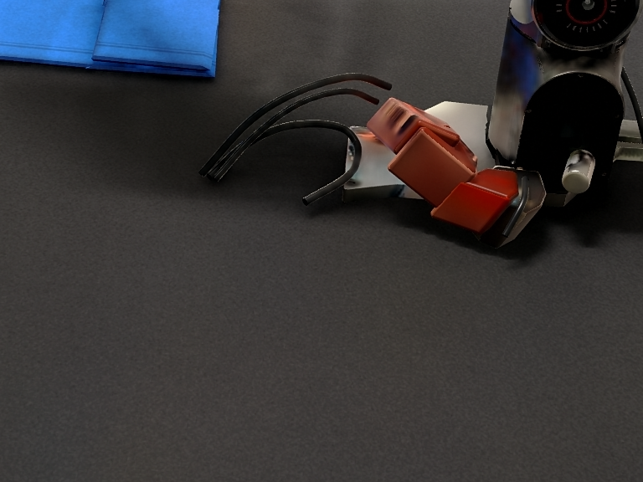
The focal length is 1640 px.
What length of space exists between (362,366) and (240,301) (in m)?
0.080

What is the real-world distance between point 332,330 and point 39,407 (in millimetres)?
164

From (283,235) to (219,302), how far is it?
7.3cm

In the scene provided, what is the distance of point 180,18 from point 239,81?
0.241 feet

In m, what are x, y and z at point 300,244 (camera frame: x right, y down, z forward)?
(-0.012, 0.002, 0.933)

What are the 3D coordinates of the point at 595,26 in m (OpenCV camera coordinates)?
(0.153, -0.120, 0.916)

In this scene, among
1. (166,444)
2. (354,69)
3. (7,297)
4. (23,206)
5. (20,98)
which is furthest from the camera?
(354,69)

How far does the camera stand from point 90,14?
110.8 centimetres

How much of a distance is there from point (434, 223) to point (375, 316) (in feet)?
0.322

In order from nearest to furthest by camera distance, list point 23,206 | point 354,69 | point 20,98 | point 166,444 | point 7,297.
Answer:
1. point 166,444
2. point 7,297
3. point 23,206
4. point 20,98
5. point 354,69

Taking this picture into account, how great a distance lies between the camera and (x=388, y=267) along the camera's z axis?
3.032 feet

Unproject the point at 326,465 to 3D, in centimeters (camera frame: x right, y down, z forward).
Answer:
(0.3, 10.8, 79.3)

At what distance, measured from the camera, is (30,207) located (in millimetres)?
936

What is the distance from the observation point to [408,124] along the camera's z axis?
0.937 metres

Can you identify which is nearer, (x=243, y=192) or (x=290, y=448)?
(x=290, y=448)

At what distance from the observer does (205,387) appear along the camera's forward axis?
0.829m

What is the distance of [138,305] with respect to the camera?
34.47 inches

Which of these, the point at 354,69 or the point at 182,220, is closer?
the point at 182,220

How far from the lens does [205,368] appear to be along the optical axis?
2.758ft

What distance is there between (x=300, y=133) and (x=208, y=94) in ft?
0.229

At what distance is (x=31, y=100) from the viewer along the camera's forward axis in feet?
3.363

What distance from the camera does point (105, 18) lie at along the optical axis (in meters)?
1.097

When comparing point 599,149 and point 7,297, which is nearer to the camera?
point 7,297
